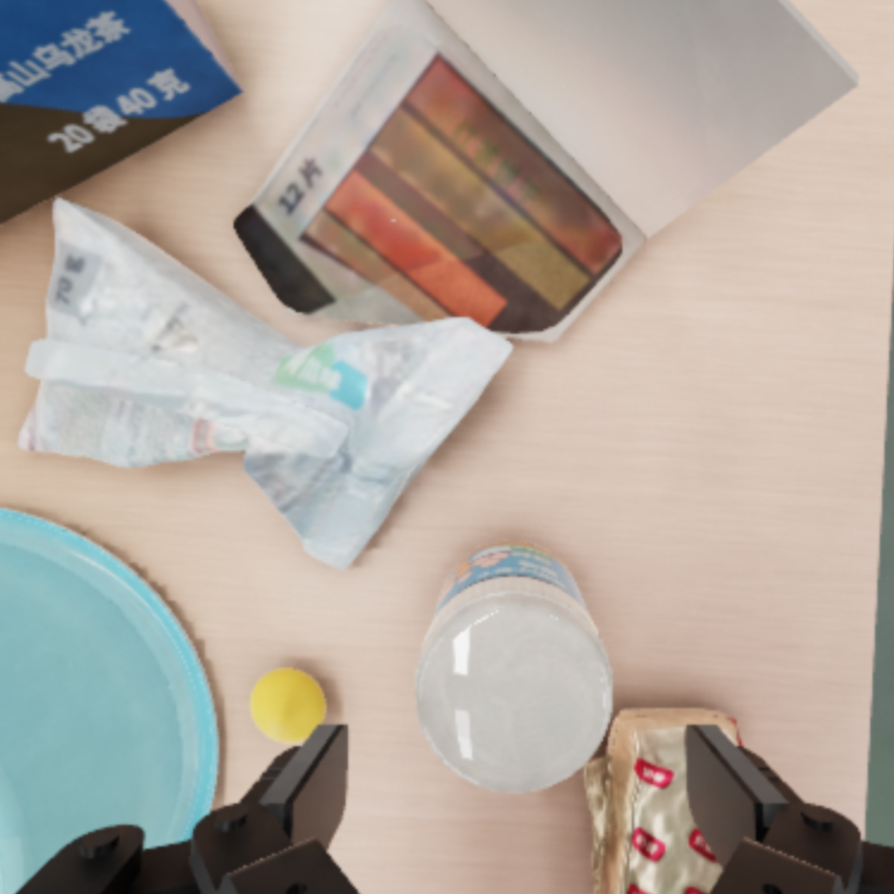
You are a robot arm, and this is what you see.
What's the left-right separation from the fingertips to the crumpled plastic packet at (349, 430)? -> Left: 2.6 inches
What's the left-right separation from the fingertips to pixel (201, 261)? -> Left: 5.7 inches
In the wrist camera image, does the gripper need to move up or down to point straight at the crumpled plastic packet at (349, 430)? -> Up
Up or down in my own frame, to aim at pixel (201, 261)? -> Up
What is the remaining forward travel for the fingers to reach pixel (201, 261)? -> 3.6 inches
